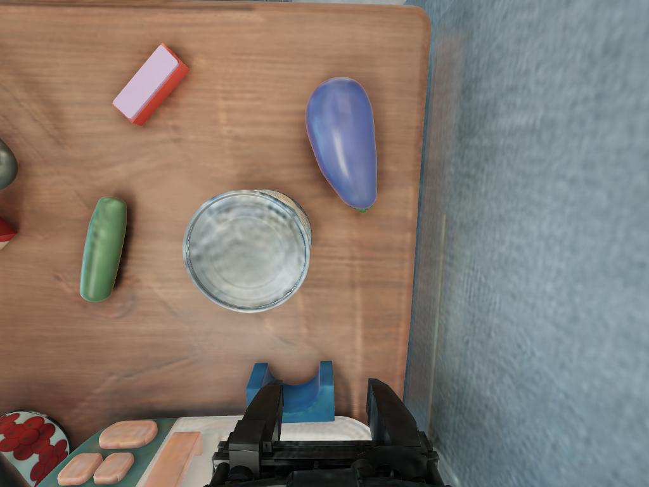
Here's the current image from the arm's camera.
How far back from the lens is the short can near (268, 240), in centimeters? 14.7 centimeters.
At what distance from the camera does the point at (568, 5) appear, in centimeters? 13.0 centimeters.
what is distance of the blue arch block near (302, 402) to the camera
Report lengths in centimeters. 20.3 centimeters.
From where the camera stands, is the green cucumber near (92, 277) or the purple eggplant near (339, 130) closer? The purple eggplant.
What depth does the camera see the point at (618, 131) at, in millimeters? 117 millimeters.
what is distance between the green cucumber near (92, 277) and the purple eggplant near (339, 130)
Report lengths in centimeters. 18.1 centimeters.
